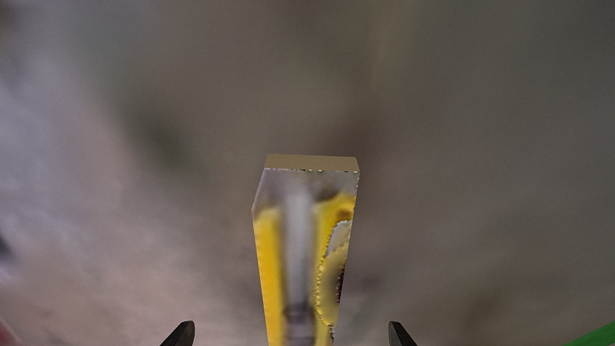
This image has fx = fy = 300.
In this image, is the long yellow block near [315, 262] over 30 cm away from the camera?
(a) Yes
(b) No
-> b
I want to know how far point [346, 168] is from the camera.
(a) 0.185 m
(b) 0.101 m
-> b
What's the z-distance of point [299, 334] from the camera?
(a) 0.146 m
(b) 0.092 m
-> a
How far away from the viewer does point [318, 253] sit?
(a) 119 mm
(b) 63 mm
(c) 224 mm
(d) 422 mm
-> a
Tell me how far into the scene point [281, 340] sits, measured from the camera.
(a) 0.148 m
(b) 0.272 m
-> a
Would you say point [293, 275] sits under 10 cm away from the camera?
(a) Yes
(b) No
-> b
